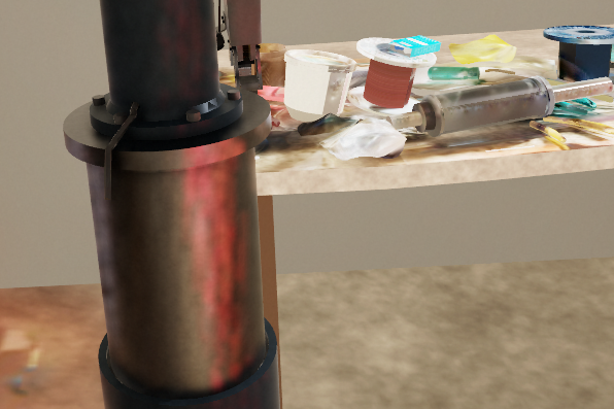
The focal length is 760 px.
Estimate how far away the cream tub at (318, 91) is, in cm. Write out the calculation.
Physical size: about 10.0 cm
Opposite edges: (284, 88), (346, 97)
Size in pixels = sqrt((346 - 284)^2 + (97 - 88)^2) = 63 px
Distance = focal length * physical size / size in pixels = 760 * 10.0 / 63 = 120.6 cm
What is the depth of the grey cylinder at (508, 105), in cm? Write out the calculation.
Physical size: about 5.8 cm
Opposite edges: (504, 83), (511, 122)
Size in pixels = sqrt((511 - 504)^2 + (122 - 83)^2) = 40 px
Distance = focal length * physical size / size in pixels = 760 * 5.8 / 40 = 110.2 cm
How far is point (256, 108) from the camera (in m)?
0.594
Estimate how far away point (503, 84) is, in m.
1.140
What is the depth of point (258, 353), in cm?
62.5
